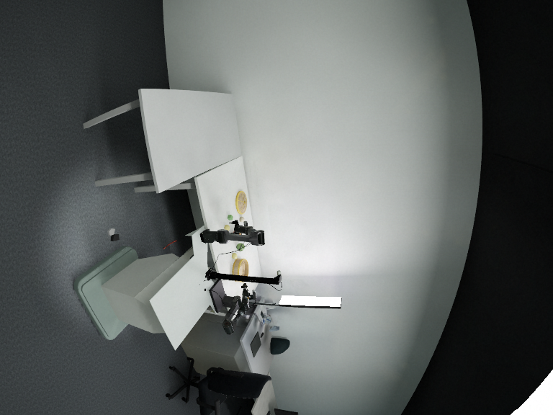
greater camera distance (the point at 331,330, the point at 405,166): the point at 331,330
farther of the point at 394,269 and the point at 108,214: the point at 394,269
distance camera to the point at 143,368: 6.1 feet
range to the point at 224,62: 6.9 feet
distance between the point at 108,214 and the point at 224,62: 5.6 feet
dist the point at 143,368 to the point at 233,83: 9.3 feet
